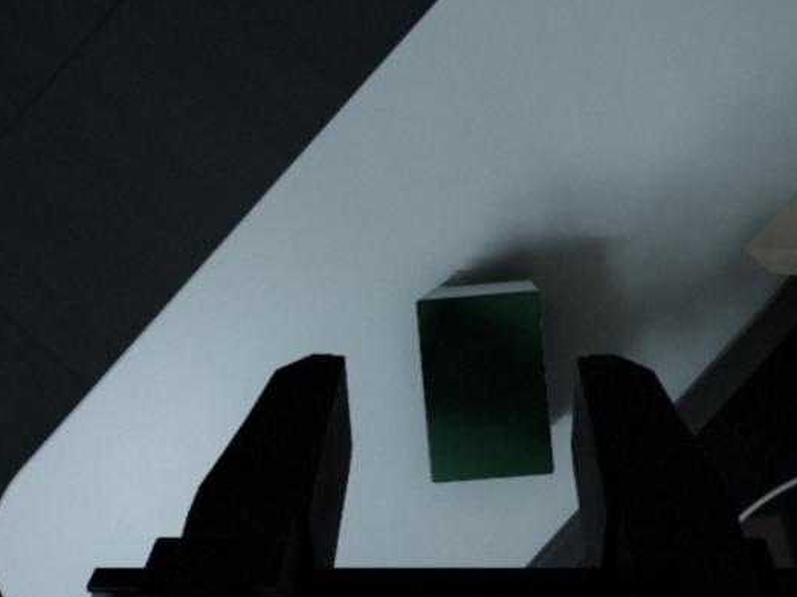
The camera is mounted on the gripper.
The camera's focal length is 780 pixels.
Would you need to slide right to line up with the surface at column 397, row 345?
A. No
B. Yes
A.
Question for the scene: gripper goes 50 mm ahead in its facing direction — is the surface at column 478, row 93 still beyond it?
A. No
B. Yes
B.
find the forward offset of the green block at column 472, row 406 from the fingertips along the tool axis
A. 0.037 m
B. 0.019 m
B.
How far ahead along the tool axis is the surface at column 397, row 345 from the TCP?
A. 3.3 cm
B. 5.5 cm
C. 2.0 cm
B.
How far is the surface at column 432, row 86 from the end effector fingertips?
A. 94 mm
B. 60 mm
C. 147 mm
A.
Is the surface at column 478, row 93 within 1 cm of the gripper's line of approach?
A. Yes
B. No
B.
